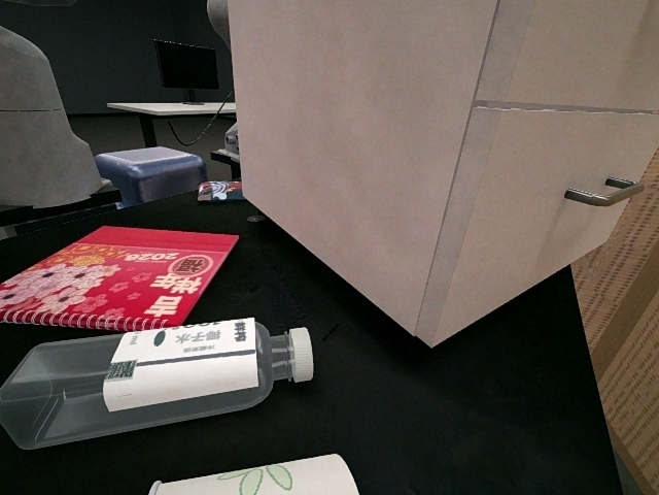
In three-dimensional space, how far apart are the red desk calendar near (x=85, y=279) and the clear bottle near (x=159, y=388), in inches? Reply in plain English.
Answer: distance from the red desk calendar near (x=85, y=279) to the clear bottle near (x=159, y=388) is roughly 8.9 inches
When you look at this picture and think about how far things are from the camera, which would you say is nearer, pixel (x=90, y=331) or the clear bottle near (x=159, y=388)? Reply in plain English.
Answer: Pixel (x=90, y=331) and the clear bottle near (x=159, y=388) differ in depth, and the closer of them is the clear bottle near (x=159, y=388).
Need to know the nearer one: the red desk calendar near (x=85, y=279) or pixel (x=532, y=359). Reply in plain English.
Answer: The red desk calendar near (x=85, y=279) and pixel (x=532, y=359) differ in depth, and the closer of them is pixel (x=532, y=359).
